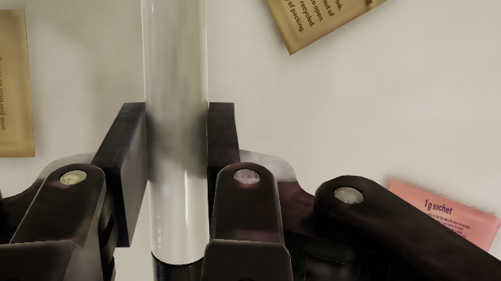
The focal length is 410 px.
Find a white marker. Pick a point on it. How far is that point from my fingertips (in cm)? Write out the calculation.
Where the fingertips would meet: at (179, 131), depth ≈ 12.6 cm
White marker: at (166, 128), depth ≈ 11.1 cm
Forward = object depth - fingertip depth = 11.1 - 12.6 = -1.5 cm
Right of the fingertips ≈ -0.2 cm
Down from the fingertips ≈ -0.3 cm
Distance = √(forward² + right² + down²) = √((-1.5)² + (-0.2)² + (-0.3)²) = 1.5 cm
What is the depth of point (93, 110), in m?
0.18
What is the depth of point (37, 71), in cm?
17.1
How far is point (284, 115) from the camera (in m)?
0.18
